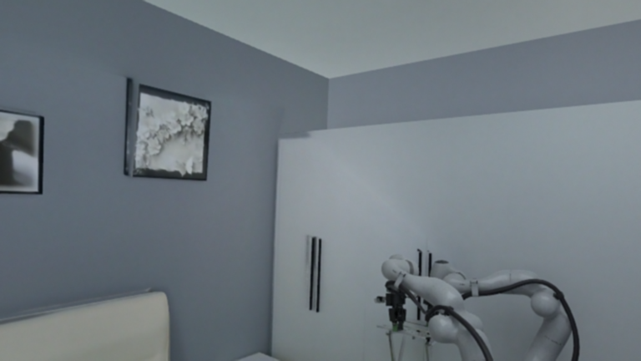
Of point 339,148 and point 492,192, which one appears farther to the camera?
point 339,148

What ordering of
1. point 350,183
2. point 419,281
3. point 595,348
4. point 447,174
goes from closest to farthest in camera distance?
point 419,281
point 595,348
point 447,174
point 350,183

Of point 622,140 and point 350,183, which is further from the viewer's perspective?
point 350,183

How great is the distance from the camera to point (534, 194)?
2006 millimetres

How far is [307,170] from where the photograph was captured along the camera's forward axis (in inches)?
115.17

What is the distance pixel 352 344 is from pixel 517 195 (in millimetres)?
1382

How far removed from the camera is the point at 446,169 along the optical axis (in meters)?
2.29

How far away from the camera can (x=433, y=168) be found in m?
2.34

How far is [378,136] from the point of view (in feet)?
8.45

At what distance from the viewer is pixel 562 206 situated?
6.334 feet

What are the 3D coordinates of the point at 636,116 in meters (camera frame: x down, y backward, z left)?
(-0.281, -1.775, -1.390)

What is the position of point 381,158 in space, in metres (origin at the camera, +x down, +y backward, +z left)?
(-0.140, -2.552, -0.388)

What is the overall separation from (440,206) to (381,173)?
1.431 feet

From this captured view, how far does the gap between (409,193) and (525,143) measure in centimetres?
68.4

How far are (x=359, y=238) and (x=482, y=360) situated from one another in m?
1.28

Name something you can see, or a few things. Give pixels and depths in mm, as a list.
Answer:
- silver metal folding stool [430, 349]: 1981 mm

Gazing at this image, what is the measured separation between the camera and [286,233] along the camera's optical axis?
3017 mm

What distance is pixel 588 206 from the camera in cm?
186.5
